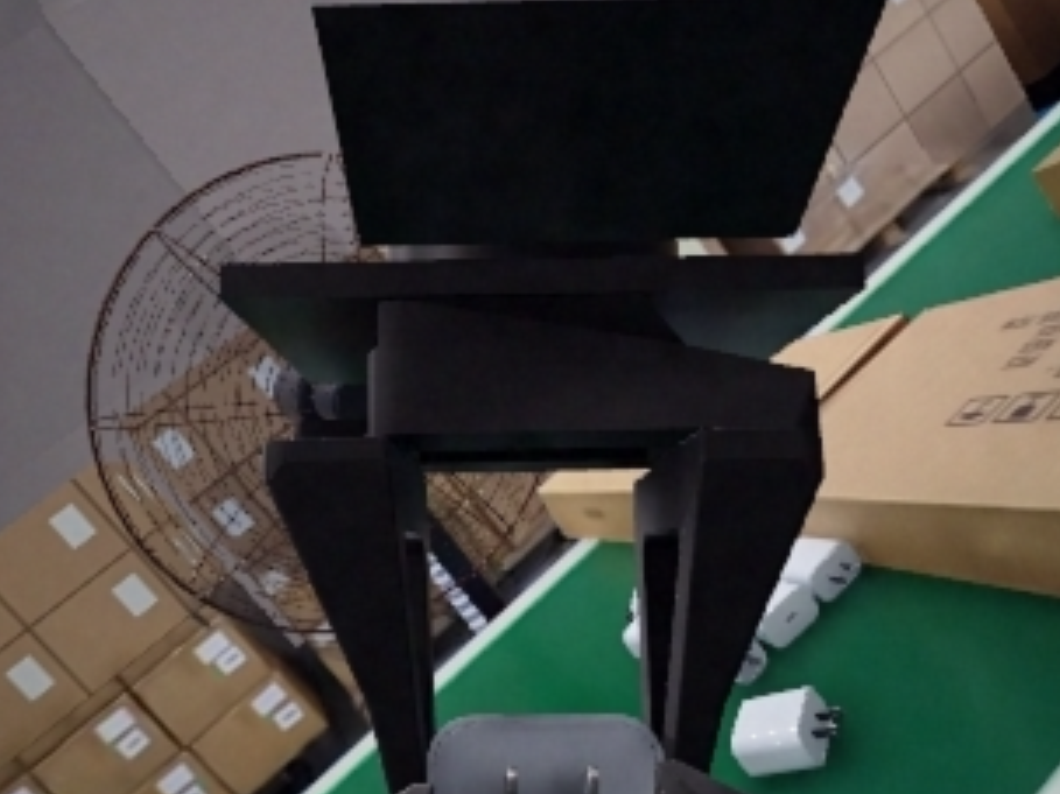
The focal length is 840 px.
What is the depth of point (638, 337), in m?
0.135
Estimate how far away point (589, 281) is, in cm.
13.2
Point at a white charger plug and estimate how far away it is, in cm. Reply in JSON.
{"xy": [781, 739], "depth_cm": 45.0}
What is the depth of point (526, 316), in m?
0.134
